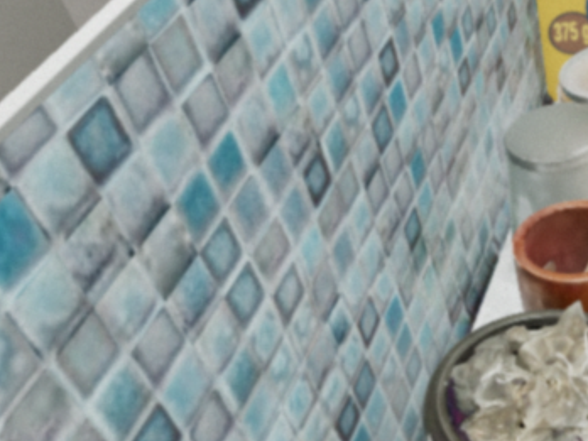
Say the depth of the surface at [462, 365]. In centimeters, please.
about 52.6 centimetres
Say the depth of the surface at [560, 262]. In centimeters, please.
about 65.3 centimetres
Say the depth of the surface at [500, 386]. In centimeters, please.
about 51.0 centimetres
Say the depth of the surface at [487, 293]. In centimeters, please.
about 77.7 centimetres
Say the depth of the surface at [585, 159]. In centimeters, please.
about 64.6 centimetres
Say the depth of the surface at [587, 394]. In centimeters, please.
about 47.7 centimetres
